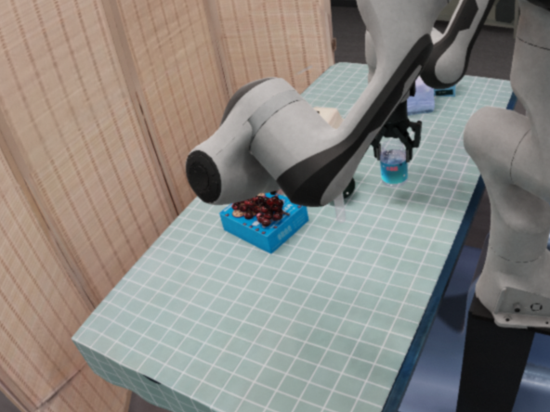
| which farther the spot at pixel column 205, row 263 or the spot at pixel column 94, row 174 | spot at pixel column 94, row 174 |
| depth reading for the spot at pixel column 386, row 388 (m) | 0.87 |
| farther of the spot at pixel column 172, row 96 and the spot at pixel column 263, row 386 | spot at pixel column 172, row 96 |
| estimated depth of the spot at pixel column 3, row 71 (m) | 1.24 |
| the spot at pixel column 414, row 176 z distance from camera (m) | 1.34 |
